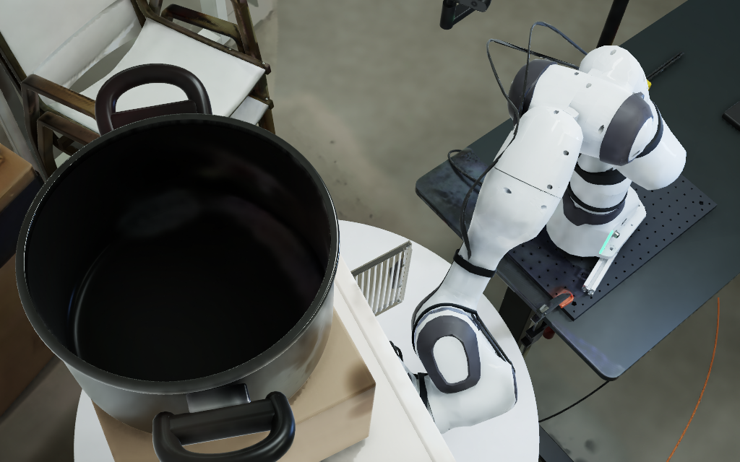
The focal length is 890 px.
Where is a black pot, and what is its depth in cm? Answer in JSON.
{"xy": [173, 282], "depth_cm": 82.2}
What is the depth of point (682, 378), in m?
2.627
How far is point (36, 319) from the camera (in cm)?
65.5
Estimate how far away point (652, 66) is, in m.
2.211
